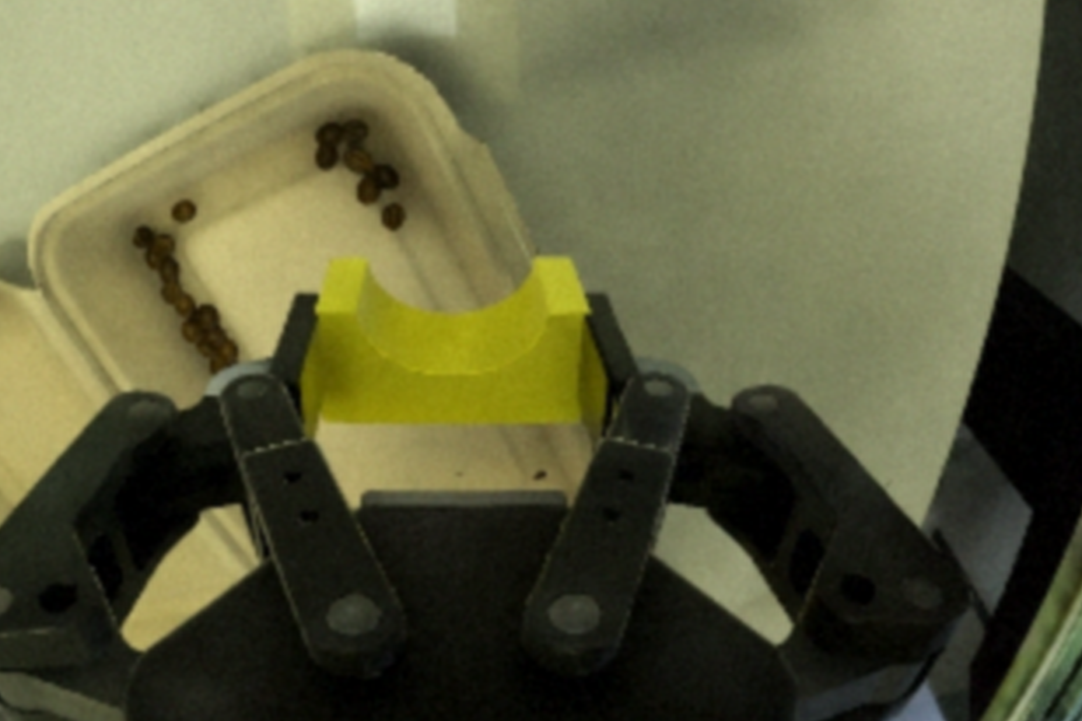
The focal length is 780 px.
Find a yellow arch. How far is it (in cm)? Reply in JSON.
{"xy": [362, 351], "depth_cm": 16.6}
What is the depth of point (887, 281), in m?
0.284
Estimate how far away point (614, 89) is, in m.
0.258
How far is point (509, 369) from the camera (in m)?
0.168
